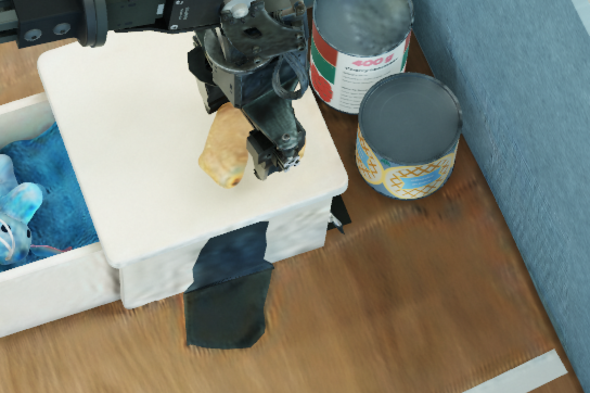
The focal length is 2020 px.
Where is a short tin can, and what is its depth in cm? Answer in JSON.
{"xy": [411, 136], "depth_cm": 125.3}
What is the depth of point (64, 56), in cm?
122.9
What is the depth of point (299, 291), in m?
1.27
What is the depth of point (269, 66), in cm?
109.6
